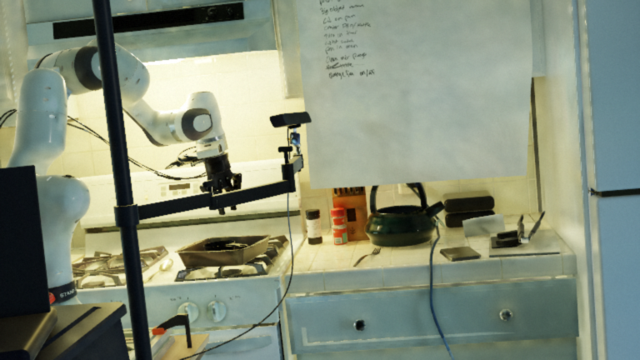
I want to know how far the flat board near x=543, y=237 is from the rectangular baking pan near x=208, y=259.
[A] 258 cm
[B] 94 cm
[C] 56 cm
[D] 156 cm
B

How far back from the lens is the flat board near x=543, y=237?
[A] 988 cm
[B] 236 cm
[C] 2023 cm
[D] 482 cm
B

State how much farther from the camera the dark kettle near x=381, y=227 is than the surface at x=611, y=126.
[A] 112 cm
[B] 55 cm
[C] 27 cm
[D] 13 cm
B

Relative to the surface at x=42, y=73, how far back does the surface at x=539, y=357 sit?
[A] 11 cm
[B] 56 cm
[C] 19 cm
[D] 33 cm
D

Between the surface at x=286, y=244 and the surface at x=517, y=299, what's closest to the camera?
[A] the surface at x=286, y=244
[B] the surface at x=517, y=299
B

